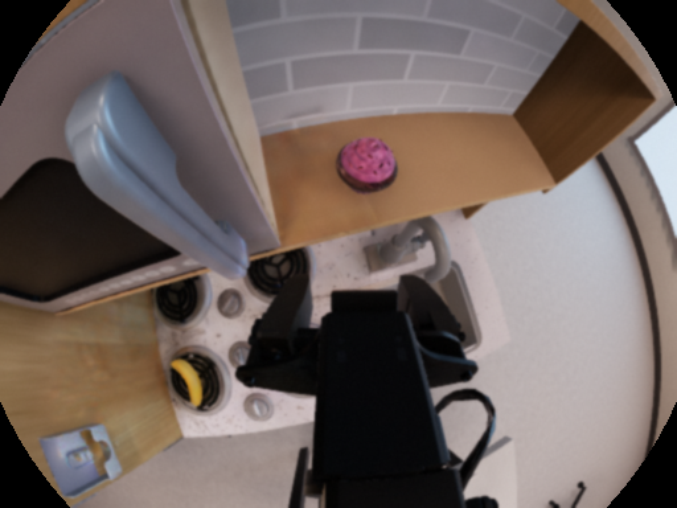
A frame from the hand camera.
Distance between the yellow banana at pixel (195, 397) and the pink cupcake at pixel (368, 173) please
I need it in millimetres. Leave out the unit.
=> 423
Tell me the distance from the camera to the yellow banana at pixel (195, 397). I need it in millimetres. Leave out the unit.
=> 330
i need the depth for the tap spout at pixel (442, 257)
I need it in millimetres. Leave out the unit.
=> 270
